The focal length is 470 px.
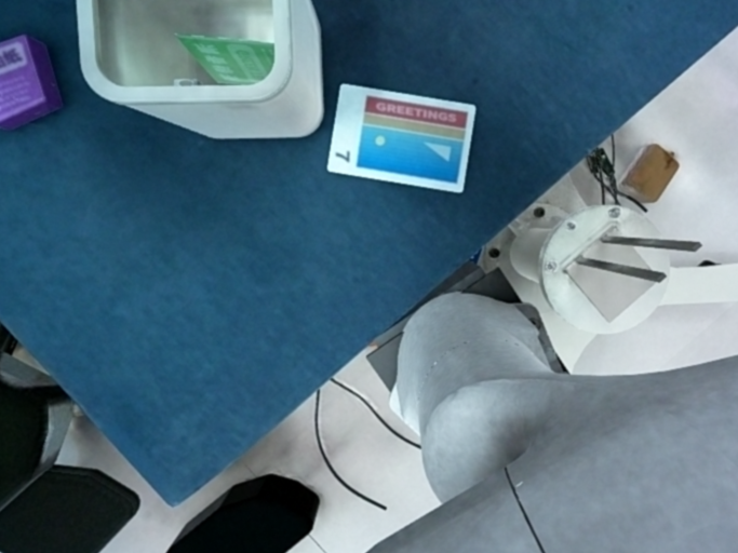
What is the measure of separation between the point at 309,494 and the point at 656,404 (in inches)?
48.86

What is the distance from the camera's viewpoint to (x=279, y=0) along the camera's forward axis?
1.038ft

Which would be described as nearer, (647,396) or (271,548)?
(647,396)

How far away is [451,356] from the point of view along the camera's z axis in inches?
13.69

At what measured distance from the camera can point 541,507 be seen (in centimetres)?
15.8

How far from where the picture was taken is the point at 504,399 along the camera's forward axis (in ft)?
0.822

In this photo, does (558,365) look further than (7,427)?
No

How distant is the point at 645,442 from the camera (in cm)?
15.3

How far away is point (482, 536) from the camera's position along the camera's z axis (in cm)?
16.1

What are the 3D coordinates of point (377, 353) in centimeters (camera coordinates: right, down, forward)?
(1.3, 8.1, 50.5)

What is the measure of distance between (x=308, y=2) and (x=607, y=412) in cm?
38.9

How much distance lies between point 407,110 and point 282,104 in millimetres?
168

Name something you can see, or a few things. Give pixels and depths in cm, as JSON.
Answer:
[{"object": "postcard", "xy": [435, 154], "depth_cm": 48.1}, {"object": "brown box", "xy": [639, 175], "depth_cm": 108.3}, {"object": "purple box", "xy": [1, 85], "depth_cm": 47.9}]

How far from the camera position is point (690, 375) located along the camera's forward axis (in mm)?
173

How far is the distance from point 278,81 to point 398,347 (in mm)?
290

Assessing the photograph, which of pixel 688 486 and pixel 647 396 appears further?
pixel 647 396

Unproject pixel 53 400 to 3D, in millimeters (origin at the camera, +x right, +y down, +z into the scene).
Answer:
(-493, 194, 825)

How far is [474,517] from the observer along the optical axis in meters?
0.171
